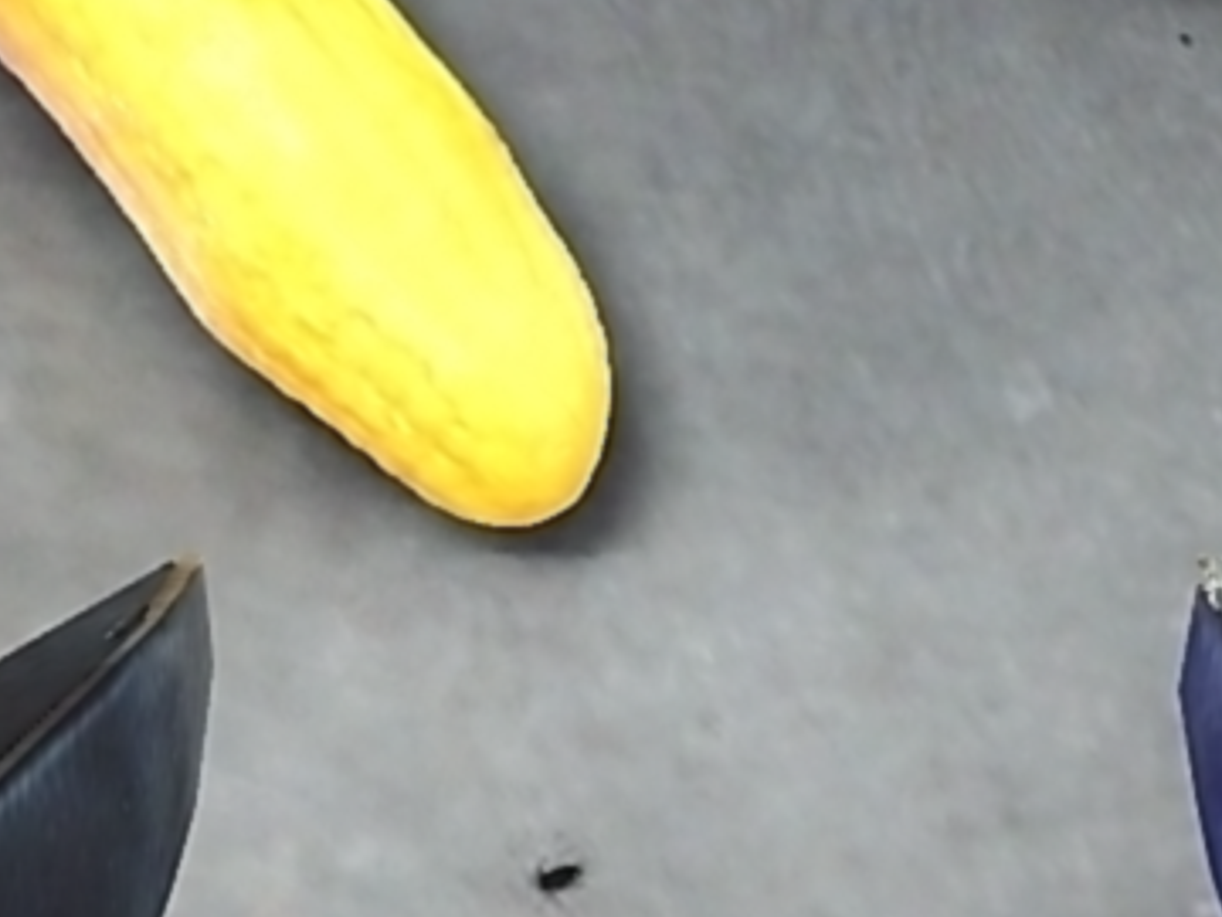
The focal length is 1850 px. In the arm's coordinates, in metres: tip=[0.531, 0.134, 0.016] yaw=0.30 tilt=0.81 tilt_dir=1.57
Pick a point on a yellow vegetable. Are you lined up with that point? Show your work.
Yellow vegetable: pixel (358, 246)
Where the gripper would land if it went straight down: (433, 775)
Offset right in the image ≈ -0.019 m
Offset up in the image ≈ 0.051 m
Image right, in the arm's axes = (cos(yaw), sin(yaw)) = (cos(0.30), sin(0.30)) = (0.955, 0.296)
Image up, in the arm's axes = (-sin(yaw), cos(yaw)) = (-0.296, 0.955)
Move = offset right × image right + offset up × image up = -0.019 × (0.955, 0.296) + 0.051 × (-0.296, 0.955) = (-0.033, 0.043) m
Target = tip + move = (0.531, 0.134) + (-0.033, 0.043) = (0.498, 0.177) m
Distance to move = √((-0.033)² + 0.043²) = 0.054 m
Lined up (within 0.02 m)? 0.054 ≥ 0.02, so no
